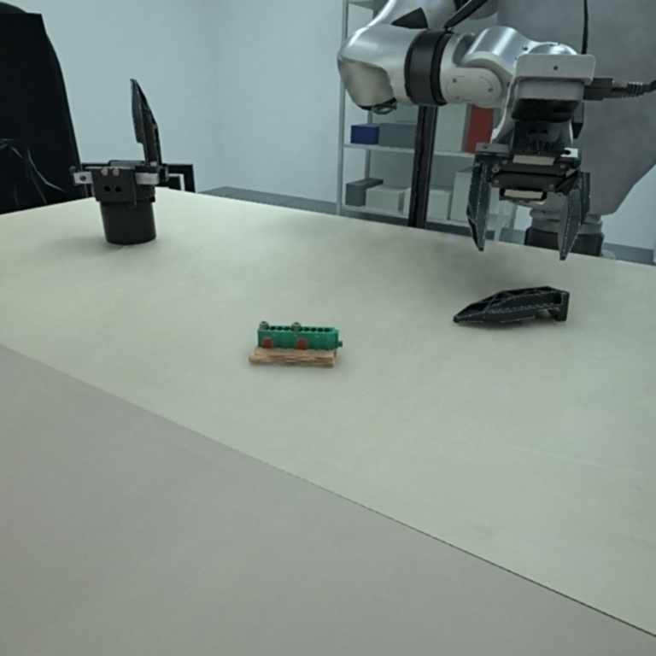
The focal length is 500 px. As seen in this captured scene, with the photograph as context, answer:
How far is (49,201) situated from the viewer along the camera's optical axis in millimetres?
1247

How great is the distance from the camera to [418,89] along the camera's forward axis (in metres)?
0.48

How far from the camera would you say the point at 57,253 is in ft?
1.53

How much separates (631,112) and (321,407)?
19.24 inches

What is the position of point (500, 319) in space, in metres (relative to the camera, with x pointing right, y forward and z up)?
(0.118, 0.341, 0.006)

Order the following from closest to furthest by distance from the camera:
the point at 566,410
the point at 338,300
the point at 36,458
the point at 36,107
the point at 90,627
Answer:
1. the point at 90,627
2. the point at 36,458
3. the point at 566,410
4. the point at 338,300
5. the point at 36,107

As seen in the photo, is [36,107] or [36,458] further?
[36,107]

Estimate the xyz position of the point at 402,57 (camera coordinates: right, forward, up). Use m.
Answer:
(0.070, 0.471, 0.254)

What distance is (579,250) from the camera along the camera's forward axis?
0.63 metres

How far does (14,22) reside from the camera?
122.4 centimetres

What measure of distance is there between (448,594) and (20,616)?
13.3cm

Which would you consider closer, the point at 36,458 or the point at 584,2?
the point at 36,458

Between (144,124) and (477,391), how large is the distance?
0.38m

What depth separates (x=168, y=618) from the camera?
0.15m

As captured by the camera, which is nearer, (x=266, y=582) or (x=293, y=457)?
(x=266, y=582)

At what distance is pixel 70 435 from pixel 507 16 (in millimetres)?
593

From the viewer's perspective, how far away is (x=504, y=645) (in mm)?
148

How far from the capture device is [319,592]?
162 mm

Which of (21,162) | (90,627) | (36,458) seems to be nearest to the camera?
(90,627)

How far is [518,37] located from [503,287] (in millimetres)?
221

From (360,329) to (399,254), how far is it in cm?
17.5

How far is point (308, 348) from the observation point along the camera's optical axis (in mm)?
297

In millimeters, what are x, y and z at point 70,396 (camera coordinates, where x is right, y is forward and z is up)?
(-132, 257, -35)
